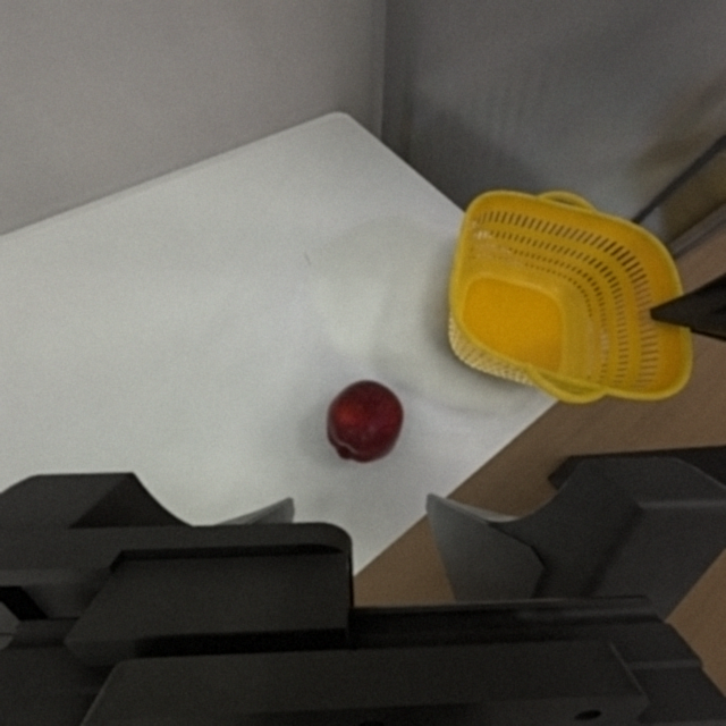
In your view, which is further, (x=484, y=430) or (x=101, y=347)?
(x=101, y=347)

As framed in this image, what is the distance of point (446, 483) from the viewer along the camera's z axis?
0.823 ft

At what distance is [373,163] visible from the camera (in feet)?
1.420

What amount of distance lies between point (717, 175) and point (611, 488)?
1.259 feet

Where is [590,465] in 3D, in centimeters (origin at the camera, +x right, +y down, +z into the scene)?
(4.2, 1.9, 4.8)

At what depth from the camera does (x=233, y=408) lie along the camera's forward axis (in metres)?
0.277

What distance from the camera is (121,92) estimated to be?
0.338 m

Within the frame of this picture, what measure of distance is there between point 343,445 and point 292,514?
0.241 feet

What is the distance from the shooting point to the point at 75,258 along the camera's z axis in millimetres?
352

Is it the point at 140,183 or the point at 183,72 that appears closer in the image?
the point at 183,72

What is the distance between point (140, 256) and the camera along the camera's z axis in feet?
1.161

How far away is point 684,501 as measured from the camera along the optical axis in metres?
0.041

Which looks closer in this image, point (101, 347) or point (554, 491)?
point (101, 347)

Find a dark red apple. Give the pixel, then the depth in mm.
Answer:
(365, 418), 204 mm

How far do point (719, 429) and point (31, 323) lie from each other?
1.984m

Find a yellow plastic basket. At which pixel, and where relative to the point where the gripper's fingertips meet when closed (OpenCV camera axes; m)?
(533, 347), offset (0.194, -0.096, 0.147)

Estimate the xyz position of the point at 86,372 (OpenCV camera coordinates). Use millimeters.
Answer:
(-308, 11, 291)

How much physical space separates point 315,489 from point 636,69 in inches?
19.27

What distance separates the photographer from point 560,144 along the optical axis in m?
0.313
